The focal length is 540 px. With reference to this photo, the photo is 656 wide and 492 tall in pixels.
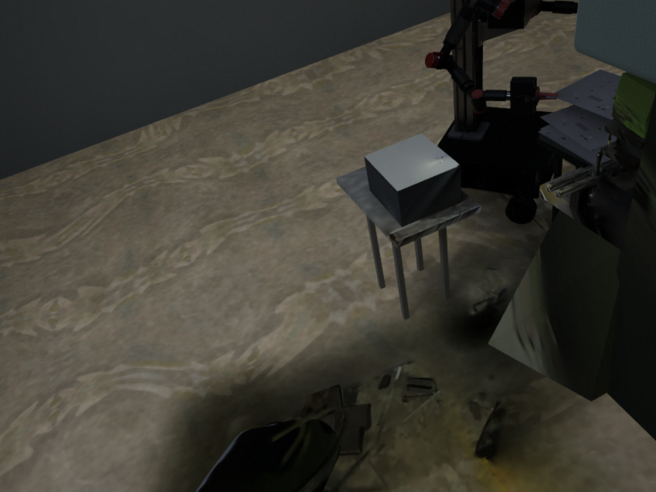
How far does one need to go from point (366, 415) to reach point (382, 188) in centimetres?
91.0

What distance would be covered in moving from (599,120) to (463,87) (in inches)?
21.92

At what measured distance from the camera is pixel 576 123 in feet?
6.606

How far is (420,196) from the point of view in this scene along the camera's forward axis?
6.624ft

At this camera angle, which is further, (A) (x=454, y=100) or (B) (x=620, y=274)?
(A) (x=454, y=100)

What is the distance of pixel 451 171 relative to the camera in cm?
200.6

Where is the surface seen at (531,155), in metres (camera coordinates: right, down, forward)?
(1.036, -0.458, 2.748)

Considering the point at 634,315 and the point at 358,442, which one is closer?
the point at 634,315

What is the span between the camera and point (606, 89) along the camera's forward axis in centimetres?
203.1

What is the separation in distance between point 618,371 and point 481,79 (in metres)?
1.607

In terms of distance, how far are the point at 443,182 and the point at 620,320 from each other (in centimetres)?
75.9

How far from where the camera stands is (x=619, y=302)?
1.779m

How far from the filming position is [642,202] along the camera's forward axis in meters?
1.499

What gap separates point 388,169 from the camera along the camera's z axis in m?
2.069

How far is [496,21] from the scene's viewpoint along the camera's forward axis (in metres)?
2.400

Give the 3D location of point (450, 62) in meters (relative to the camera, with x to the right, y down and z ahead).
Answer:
(0.539, -0.803, 2.370)
